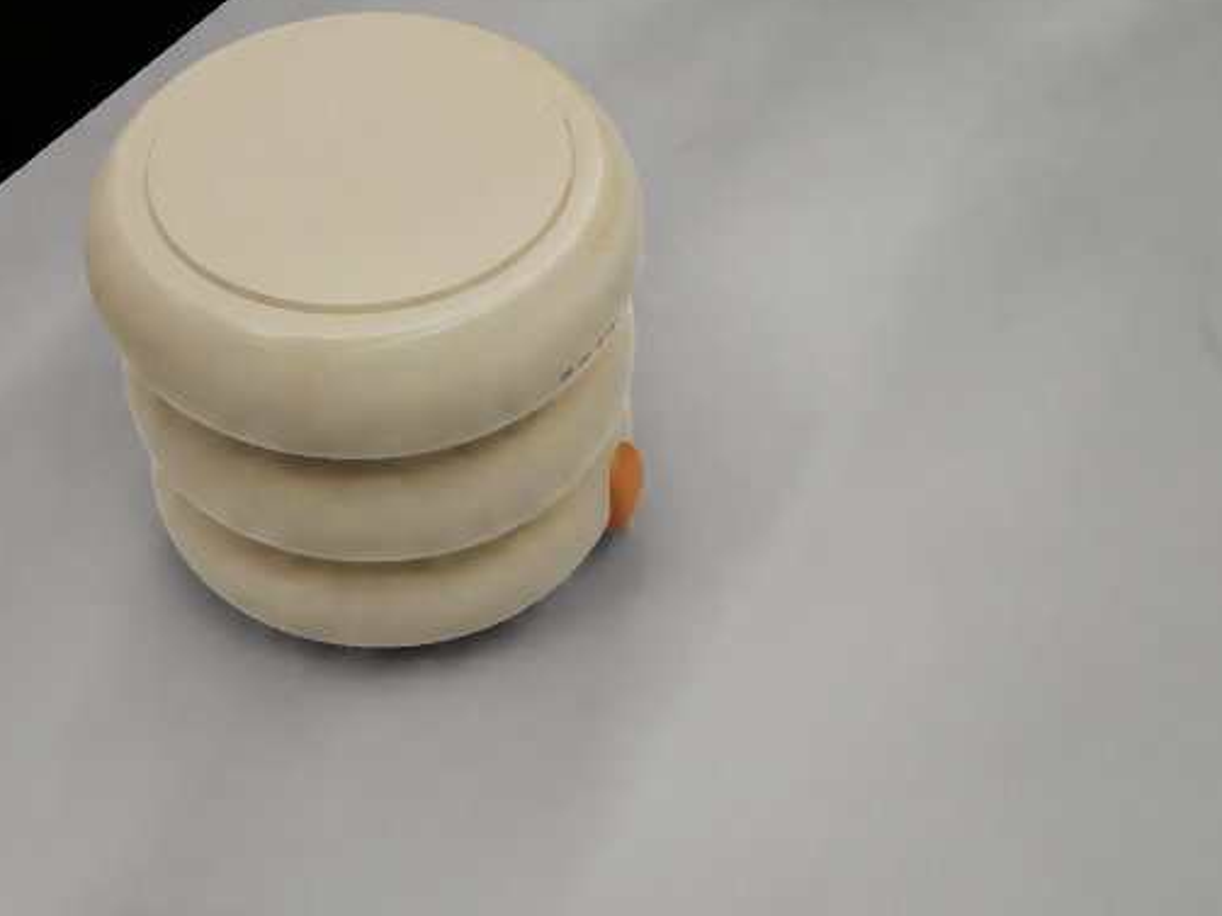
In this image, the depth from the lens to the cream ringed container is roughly 26.6 cm.
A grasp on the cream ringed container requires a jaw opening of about 9.9 cm.
